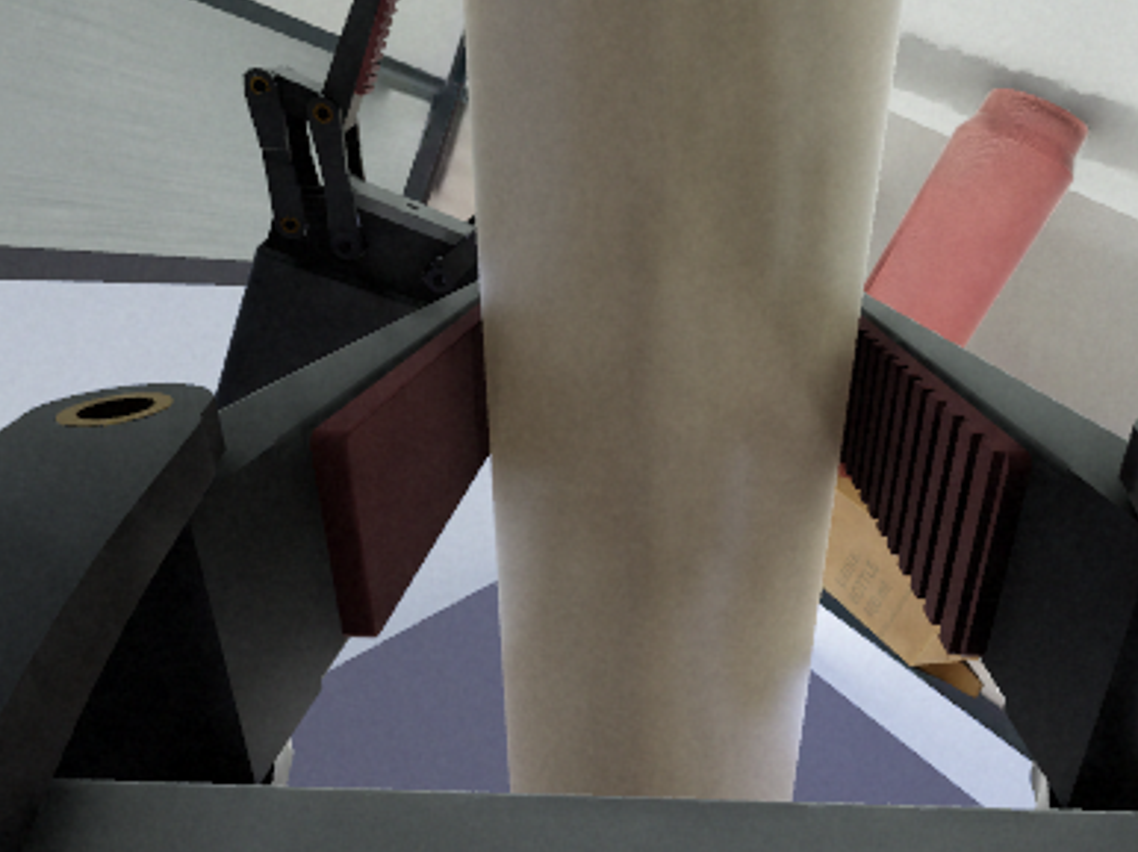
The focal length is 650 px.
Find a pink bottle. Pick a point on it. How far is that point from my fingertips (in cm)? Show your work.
Where the fingertips would meet: at (669, 340), depth: about 12.4 cm
Pink bottle: at (1033, 151), depth: about 27.9 cm
Forward = object depth - fingertip depth = 27.9 - 12.4 = 15.5 cm
Right of the fingertips: about 15.8 cm
Down from the fingertips: about -9.5 cm
Straight-line distance = sqrt(forward^2 + right^2 + down^2) = sqrt(15.5^2 + 15.8^2 + (-9.5)^2) = 24.1 cm
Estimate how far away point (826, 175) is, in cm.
7.3
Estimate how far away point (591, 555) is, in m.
0.09
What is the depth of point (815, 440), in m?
0.09
